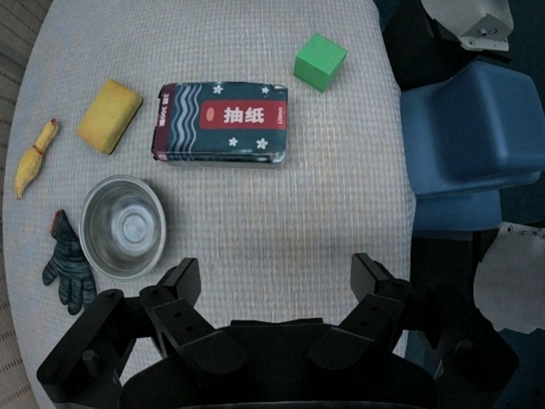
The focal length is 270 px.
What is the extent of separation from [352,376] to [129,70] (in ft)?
1.531

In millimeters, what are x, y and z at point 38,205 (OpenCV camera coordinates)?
(-394, 2, 342)

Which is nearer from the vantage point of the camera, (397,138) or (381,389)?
(381,389)

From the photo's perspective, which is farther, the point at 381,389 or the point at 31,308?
the point at 31,308

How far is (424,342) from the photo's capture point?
0.091 meters

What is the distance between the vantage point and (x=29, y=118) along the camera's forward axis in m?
0.353

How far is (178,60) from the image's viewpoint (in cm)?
35.9

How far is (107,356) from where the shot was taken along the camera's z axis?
0.237 feet

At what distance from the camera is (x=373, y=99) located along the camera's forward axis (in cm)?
35.6

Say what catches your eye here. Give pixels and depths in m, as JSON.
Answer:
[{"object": "green cube", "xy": [318, 59], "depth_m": 0.306}, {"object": "dark grey striped glove", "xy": [77, 265], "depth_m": 0.325}, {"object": "yellow sponge", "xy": [103, 130], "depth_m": 0.321}, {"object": "steel bowl", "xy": [123, 223], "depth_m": 0.341}, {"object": "yellow rubber chicken", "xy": [24, 172], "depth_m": 0.315}]

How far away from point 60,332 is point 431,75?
906mm

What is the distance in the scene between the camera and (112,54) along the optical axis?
1.181 feet

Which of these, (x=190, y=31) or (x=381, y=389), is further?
(x=190, y=31)

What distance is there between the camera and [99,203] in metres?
0.312

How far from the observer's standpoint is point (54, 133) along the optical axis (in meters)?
0.340

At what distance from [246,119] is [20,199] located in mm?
434

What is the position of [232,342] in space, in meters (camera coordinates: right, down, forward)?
(-0.010, 0.034, 0.061)

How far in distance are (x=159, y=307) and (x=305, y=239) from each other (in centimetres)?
27.3
